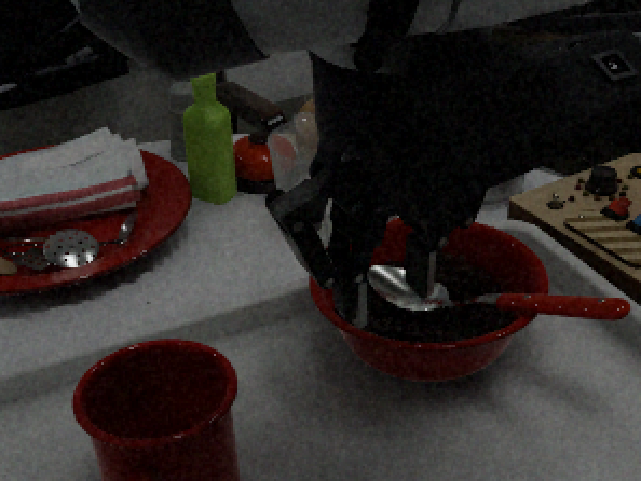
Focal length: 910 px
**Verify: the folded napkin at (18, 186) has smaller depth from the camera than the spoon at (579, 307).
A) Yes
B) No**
B

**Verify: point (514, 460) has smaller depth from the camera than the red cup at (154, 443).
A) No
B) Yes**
A

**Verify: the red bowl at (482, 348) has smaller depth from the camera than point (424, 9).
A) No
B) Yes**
A

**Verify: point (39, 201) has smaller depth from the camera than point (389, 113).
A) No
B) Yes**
A

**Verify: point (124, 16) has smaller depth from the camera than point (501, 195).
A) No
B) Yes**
B

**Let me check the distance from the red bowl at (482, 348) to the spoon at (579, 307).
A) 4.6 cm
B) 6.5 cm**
B

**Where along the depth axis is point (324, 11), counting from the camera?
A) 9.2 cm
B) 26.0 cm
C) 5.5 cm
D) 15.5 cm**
B

